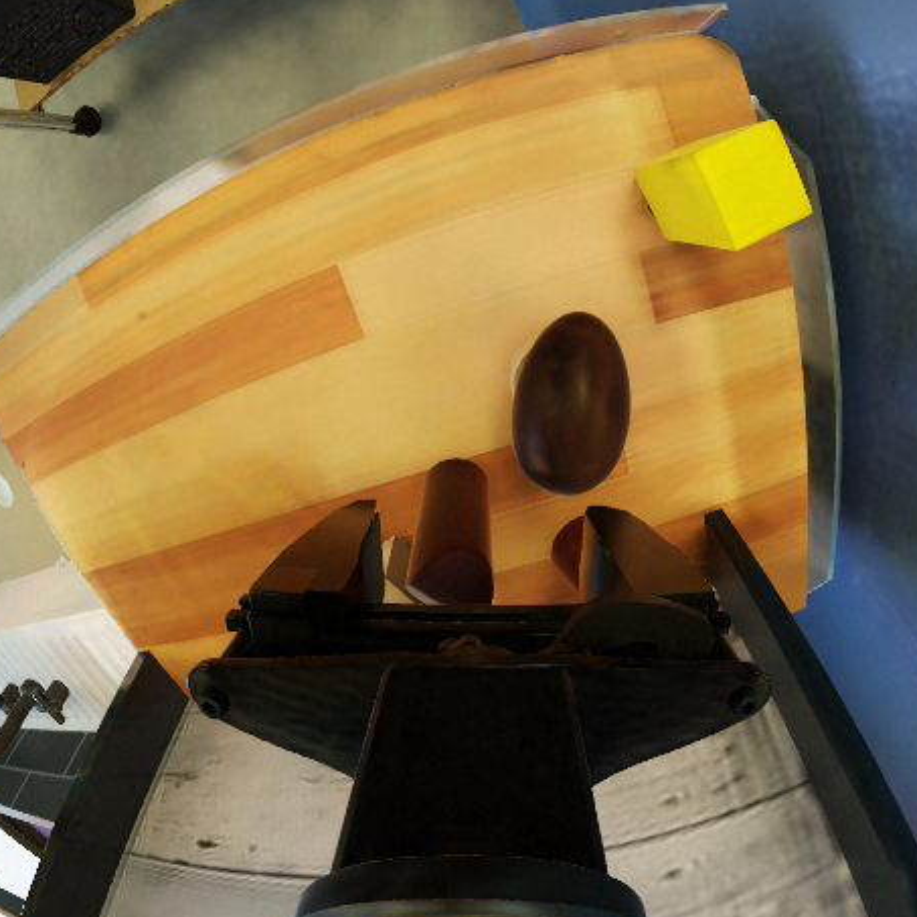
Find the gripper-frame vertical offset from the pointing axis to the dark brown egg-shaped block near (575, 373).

Up by 4.4 cm.

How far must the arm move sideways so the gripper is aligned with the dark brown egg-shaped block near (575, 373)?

Right by 2.7 cm.

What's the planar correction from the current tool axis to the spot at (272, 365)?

Left by 8.5 cm / up by 4.4 cm.

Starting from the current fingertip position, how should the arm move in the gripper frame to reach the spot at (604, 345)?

Right by 3.6 cm / up by 5.2 cm / forward by 2.9 cm.

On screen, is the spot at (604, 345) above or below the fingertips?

Above.

